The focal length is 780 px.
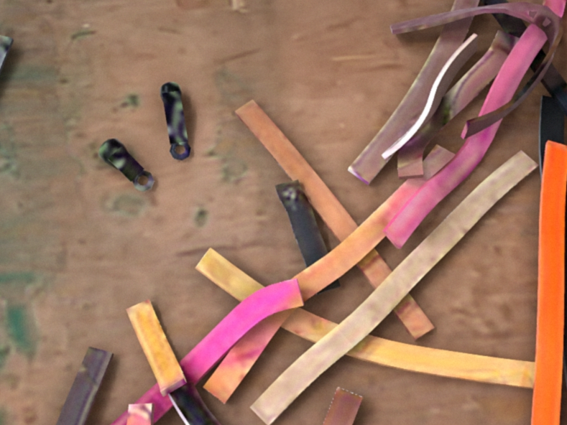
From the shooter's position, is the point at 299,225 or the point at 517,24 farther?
the point at 517,24

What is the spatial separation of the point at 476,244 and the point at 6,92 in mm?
192

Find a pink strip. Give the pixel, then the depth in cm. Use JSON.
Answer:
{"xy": [428, 197], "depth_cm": 28.5}

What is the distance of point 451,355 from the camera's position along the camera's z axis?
26.6 cm

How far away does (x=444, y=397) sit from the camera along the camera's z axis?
0.26m

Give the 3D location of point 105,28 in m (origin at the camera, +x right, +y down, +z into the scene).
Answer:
(-0.074, -0.076, 0.321)

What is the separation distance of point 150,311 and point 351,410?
7.7cm

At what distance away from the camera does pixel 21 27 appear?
0.32 metres

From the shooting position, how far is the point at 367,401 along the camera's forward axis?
0.26 metres

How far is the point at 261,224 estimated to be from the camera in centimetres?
28.7

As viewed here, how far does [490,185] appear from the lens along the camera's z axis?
0.954ft

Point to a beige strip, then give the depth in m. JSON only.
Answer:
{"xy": [415, 265], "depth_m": 0.277}

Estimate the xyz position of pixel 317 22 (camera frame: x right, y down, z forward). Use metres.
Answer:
(0.014, -0.079, 0.323)

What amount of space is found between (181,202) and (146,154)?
25mm

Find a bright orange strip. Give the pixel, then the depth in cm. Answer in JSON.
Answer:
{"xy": [553, 152], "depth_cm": 29.3}

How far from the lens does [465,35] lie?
1.037 feet

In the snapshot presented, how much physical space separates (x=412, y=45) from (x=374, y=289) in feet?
0.35

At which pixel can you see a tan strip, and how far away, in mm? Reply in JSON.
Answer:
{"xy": [494, 371], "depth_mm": 264}

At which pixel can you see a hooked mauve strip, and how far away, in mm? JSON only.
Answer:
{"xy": [529, 15], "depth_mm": 313}

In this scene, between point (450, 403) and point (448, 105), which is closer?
point (450, 403)

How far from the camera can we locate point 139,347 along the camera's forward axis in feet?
0.88
